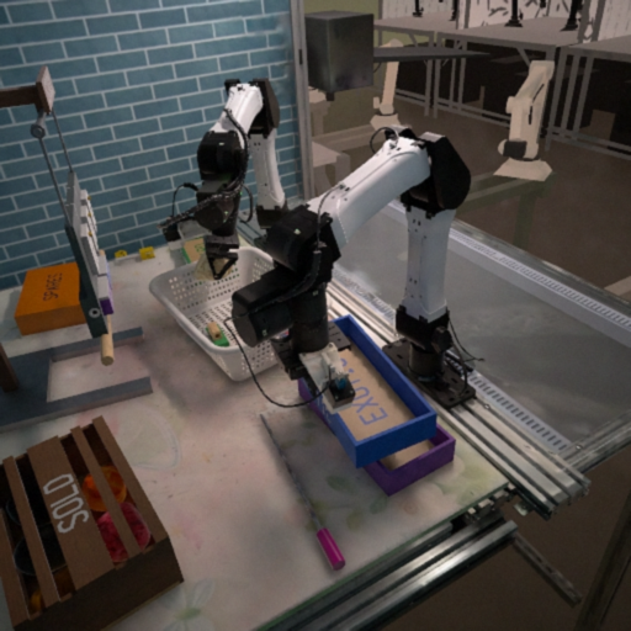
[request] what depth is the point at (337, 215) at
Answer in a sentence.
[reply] It's roughly 26.2 inches from the lens.
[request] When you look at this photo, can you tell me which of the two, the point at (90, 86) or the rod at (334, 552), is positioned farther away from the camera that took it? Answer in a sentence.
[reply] The more distant is the point at (90, 86).
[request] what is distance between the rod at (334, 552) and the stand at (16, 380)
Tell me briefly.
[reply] ~27.5 inches
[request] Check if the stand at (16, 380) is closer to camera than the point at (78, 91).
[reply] yes
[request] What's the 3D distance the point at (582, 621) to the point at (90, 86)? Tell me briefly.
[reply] About 67.6 inches, straight-line.
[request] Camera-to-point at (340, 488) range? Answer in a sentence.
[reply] That's 32.1 inches.
